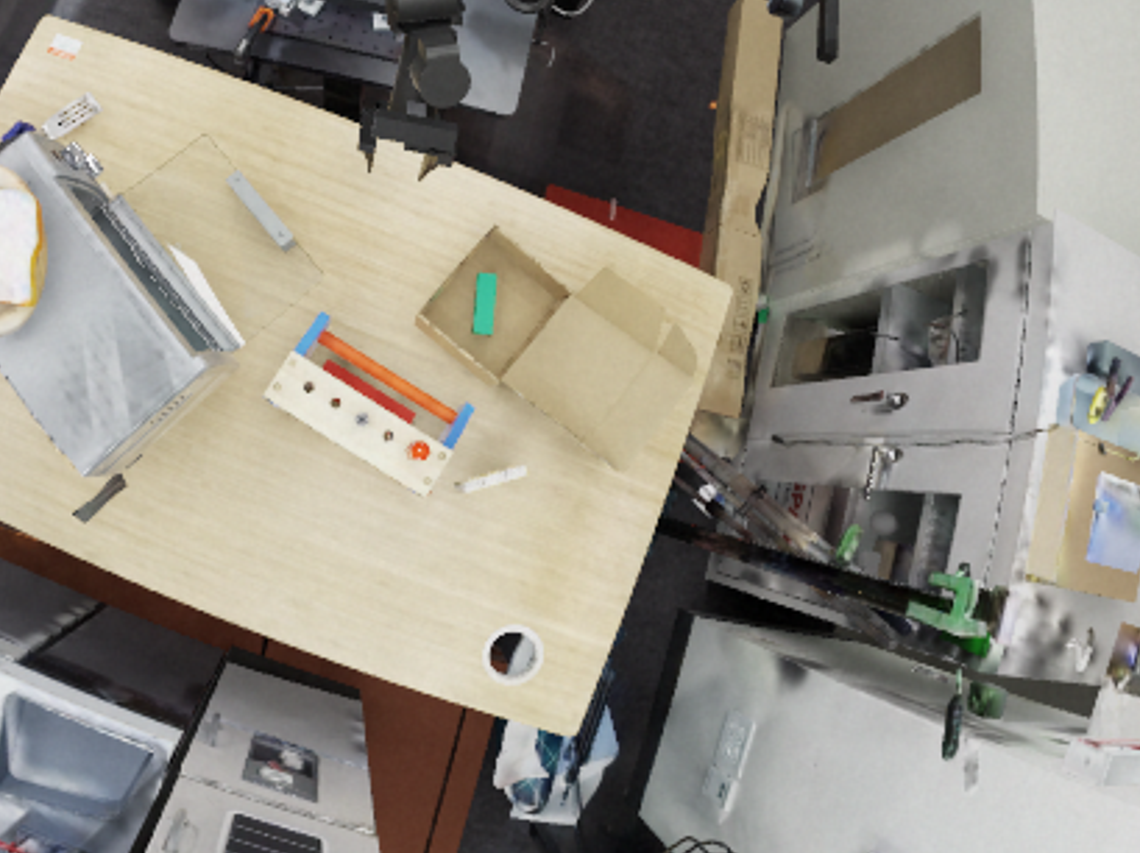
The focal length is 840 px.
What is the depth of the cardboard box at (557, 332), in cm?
123.2
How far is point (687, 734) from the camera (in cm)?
183.2
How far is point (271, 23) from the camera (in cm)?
124.0
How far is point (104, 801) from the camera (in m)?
1.069
